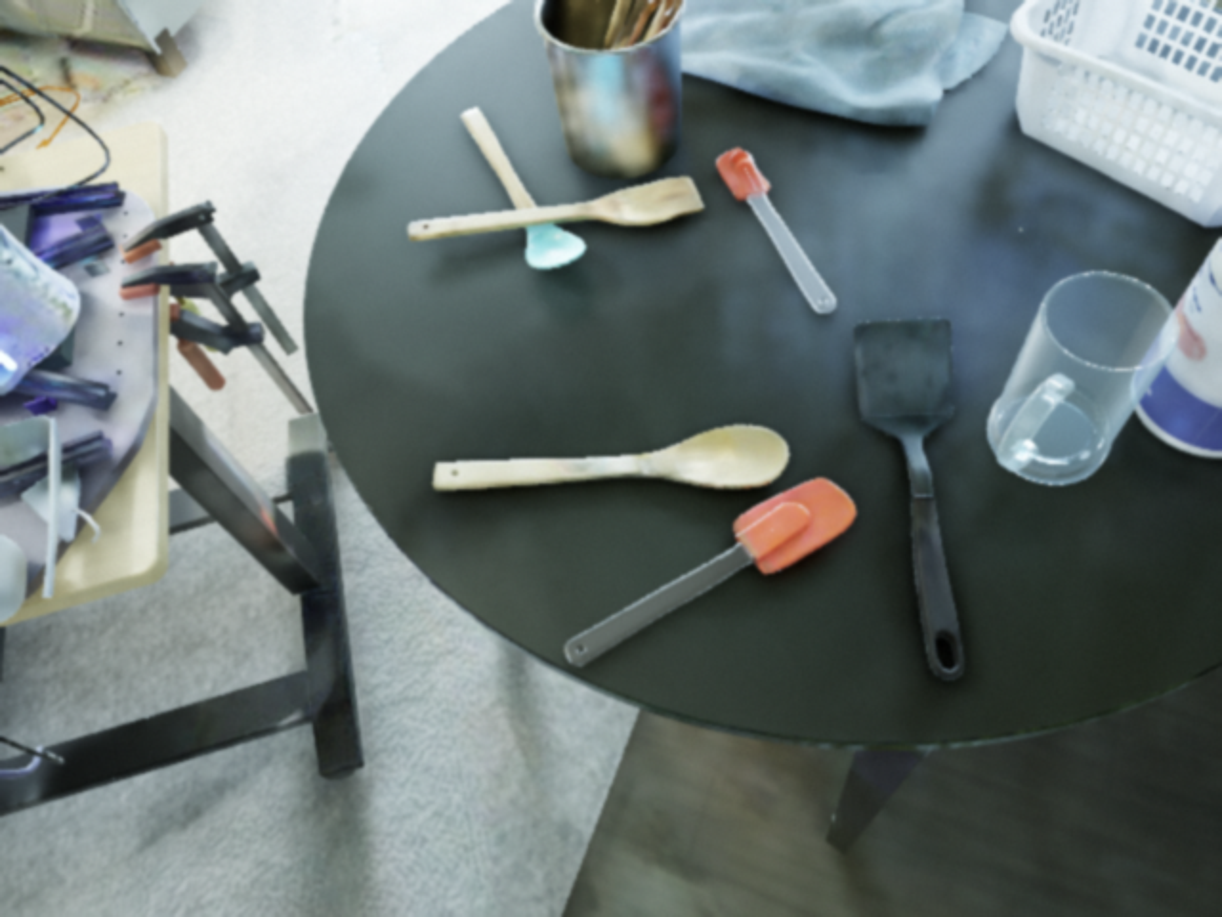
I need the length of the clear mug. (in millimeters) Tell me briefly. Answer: 169 mm.
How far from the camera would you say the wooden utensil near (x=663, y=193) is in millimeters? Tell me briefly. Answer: About 950 mm.
